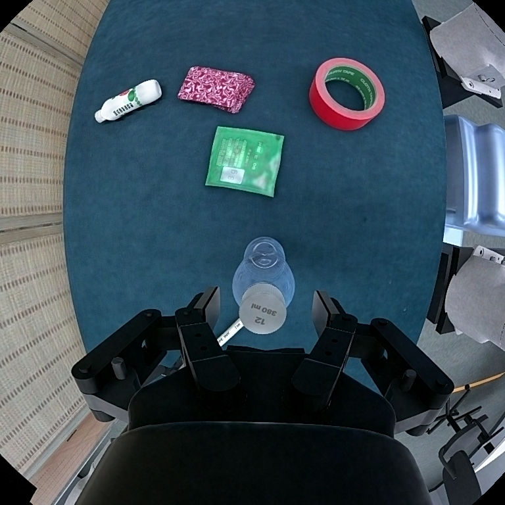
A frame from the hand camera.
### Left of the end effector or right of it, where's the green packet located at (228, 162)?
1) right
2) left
2

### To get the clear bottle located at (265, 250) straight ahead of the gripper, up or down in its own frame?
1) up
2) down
1

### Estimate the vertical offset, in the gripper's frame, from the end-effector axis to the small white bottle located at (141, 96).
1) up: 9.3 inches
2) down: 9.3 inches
1

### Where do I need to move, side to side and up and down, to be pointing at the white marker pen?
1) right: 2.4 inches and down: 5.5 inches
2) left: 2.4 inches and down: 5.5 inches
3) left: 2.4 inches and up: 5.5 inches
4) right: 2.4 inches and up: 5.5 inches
2

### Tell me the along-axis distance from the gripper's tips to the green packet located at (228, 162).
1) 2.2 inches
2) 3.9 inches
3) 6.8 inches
3

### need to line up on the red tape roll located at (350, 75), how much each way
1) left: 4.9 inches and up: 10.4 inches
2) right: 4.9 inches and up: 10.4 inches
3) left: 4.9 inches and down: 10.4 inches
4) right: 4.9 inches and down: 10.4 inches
2

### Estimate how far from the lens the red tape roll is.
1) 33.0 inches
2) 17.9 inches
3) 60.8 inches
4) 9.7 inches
4

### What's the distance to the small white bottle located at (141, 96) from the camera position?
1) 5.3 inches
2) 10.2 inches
2

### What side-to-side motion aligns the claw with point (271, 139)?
right: 0.2 inches

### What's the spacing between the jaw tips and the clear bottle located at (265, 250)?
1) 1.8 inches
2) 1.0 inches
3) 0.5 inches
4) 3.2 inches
4

